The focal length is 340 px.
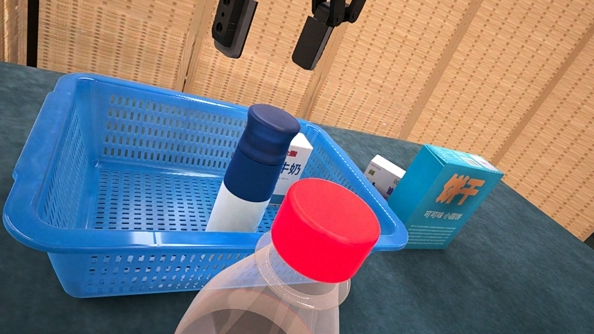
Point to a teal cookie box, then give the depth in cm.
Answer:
[429,209], 49.2 cm

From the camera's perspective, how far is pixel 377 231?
0.311 ft

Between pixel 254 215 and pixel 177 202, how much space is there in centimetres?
14.4

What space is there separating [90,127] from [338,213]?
1.311 feet

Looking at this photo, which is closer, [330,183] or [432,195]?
[330,183]

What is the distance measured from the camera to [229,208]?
0.312 m

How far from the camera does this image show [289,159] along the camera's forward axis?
44.1cm

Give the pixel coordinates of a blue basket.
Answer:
(52, 161)

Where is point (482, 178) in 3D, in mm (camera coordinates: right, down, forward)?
(271, 17, 493)

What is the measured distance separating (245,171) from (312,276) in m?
0.210

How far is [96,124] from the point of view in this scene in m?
0.400

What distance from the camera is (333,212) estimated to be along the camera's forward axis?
0.310ft

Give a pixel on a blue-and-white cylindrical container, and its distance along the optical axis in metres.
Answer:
(235,193), 0.304 metres

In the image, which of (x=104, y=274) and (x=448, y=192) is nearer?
(x=104, y=274)

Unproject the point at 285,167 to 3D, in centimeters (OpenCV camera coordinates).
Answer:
(-1.6, 0.1, 44.6)

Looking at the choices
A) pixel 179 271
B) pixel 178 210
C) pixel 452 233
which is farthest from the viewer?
pixel 452 233

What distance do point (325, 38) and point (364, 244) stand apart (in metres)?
0.213

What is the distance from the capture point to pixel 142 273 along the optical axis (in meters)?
0.267

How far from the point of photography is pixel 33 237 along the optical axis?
193mm

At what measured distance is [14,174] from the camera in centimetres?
22.9
